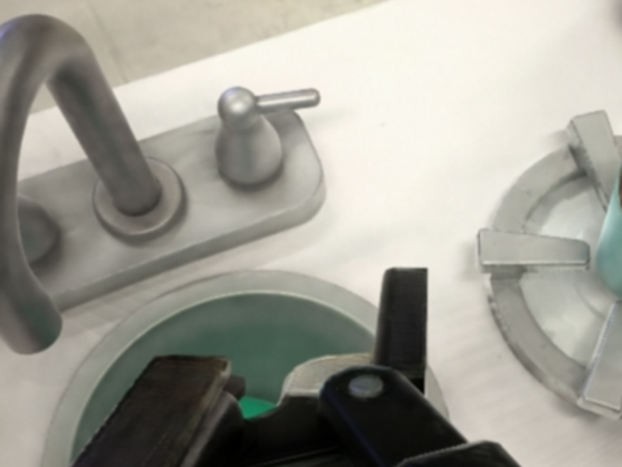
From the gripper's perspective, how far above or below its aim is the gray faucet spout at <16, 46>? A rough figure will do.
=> up: 2 cm
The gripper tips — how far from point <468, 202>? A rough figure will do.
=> 28 cm
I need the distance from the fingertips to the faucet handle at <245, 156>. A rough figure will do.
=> 26 cm
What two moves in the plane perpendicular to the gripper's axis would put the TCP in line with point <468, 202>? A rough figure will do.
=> left: 1 cm, down: 8 cm
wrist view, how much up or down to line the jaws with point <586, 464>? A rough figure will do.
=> down: 16 cm
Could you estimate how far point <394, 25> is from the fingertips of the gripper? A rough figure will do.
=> 34 cm
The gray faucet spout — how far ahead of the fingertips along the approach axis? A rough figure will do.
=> 13 cm
